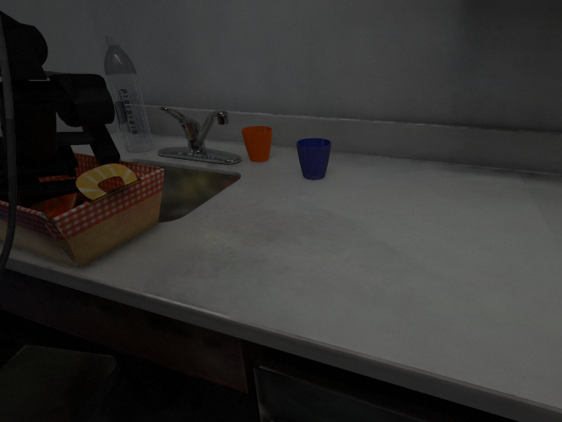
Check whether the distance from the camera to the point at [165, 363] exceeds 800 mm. No
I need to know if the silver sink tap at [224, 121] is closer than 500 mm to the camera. No
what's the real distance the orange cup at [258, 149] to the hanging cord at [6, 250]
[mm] 639 mm
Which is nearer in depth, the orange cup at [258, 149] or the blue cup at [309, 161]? The blue cup
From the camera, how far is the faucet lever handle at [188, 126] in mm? 846 mm
